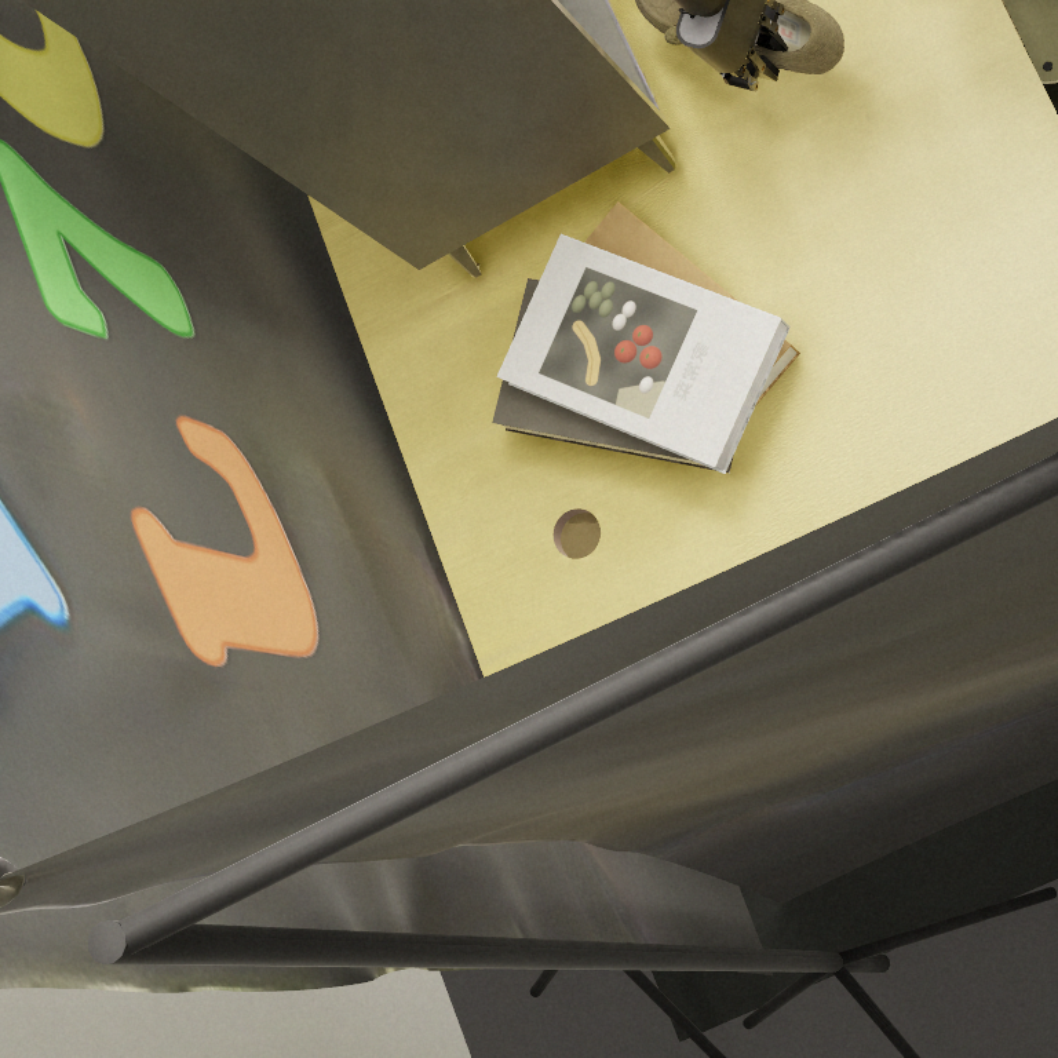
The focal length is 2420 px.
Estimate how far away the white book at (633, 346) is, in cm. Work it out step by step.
True size ≈ 27.2 cm
Opposite edges: (529, 303), (758, 398)
Size in the image = √((758 - 529)² + (398 - 303)²) = 248 px
Depth = focal length · true size / size in the image = 2420 · 27.2 / 248 = 265.4 cm
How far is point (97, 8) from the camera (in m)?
1.960
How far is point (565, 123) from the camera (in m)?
2.460
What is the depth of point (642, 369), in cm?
252.9
